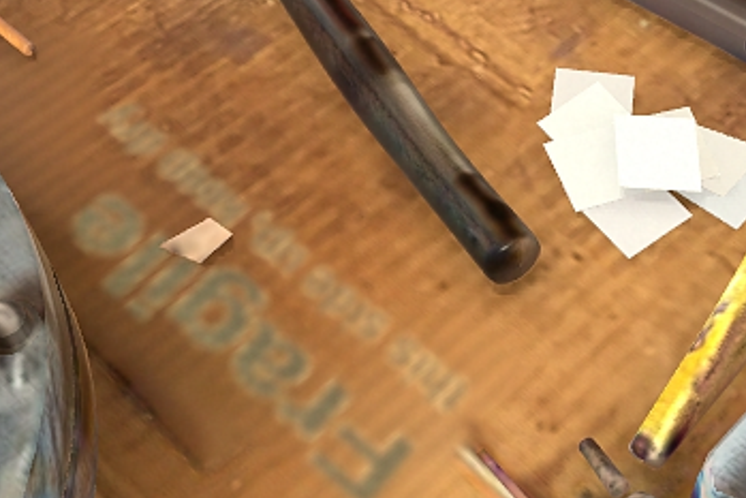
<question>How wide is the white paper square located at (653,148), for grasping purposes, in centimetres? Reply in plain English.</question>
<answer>1.9 cm or so.</answer>
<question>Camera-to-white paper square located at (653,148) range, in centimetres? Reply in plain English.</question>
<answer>The white paper square located at (653,148) sits about 29.7 cm away.</answer>
